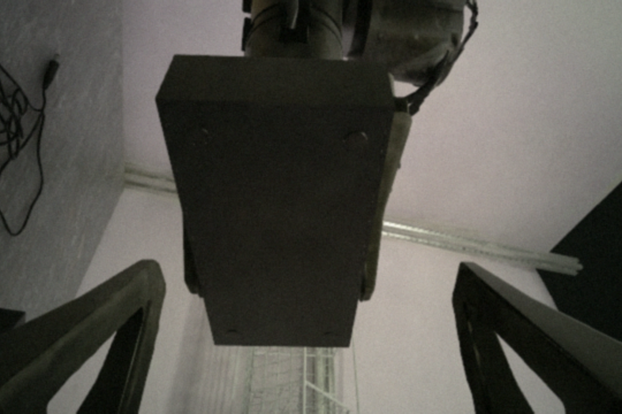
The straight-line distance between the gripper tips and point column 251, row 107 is five centimetres.
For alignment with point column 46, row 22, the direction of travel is left.
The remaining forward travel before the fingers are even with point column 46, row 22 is thirty-two centimetres.
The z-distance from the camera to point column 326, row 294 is nineteen centimetres.
